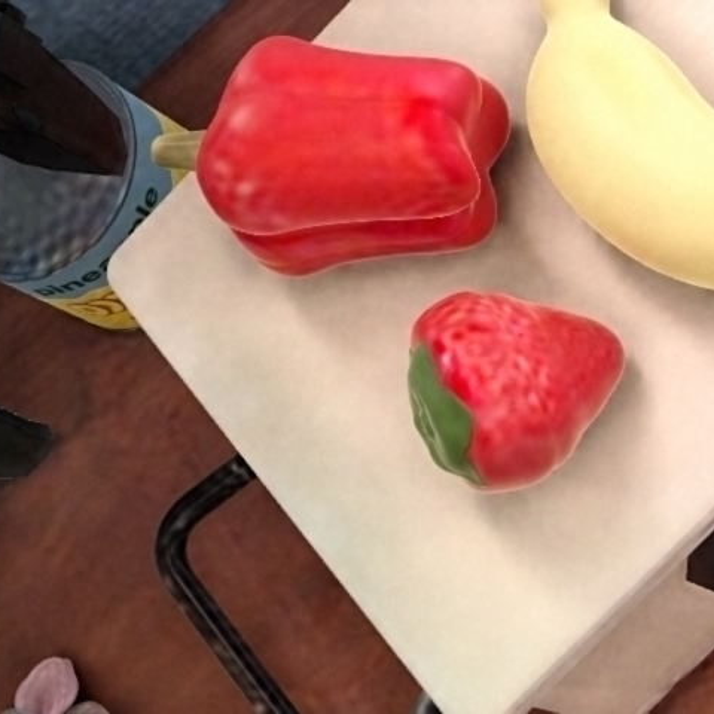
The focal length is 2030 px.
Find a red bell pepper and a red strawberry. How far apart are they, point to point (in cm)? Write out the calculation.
Red bell pepper: at (368, 188), depth: about 40.9 cm
Red strawberry: at (499, 372), depth: about 38.4 cm
Gap in the image plane: about 4.6 cm
Depth gap = 40.9 - 38.4 = 2.5 cm
Straight-line distance = sqrt(gap in the image plane^2 + depth gap^2) = sqrt(4.6^2 + 2.5^2) = 5.2 cm
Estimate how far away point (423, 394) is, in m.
0.394
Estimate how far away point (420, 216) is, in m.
0.414
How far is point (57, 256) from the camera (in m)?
0.544
